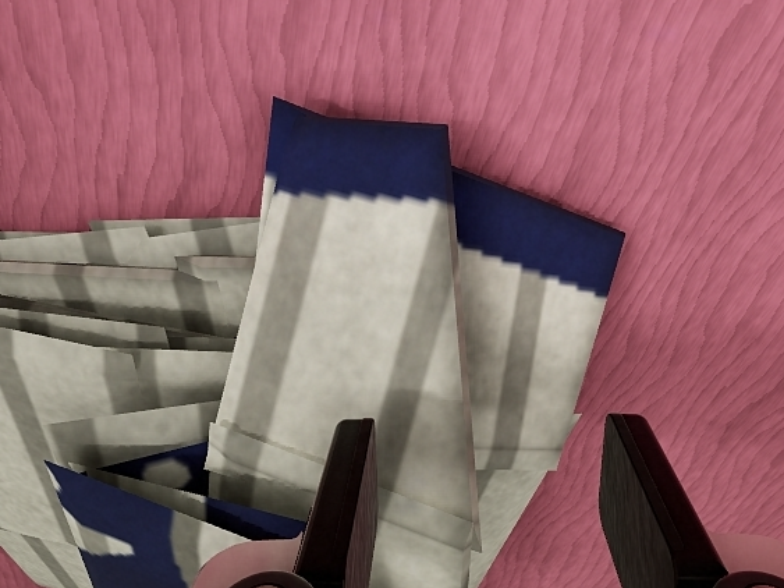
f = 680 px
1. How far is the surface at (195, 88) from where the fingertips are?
About 0.09 m.
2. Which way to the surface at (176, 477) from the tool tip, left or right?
Left.
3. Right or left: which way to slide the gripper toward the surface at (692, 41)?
Right.
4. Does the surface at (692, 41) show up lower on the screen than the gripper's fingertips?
No.
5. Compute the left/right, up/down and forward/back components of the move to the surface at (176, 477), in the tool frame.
Left: 0.06 m; down: 0.01 m; forward: 0.01 m.
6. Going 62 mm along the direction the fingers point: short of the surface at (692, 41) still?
No.
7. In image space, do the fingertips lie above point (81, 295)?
No.
